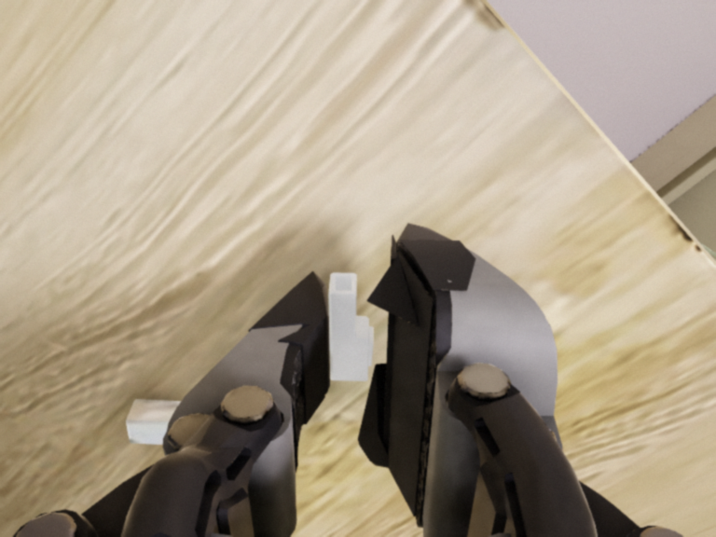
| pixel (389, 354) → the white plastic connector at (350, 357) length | 20 millimetres |
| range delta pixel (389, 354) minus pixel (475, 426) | 42 millimetres |
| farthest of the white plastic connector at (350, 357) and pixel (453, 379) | the white plastic connector at (350, 357) |
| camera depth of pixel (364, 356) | 151 millimetres |
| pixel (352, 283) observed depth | 145 millimetres |
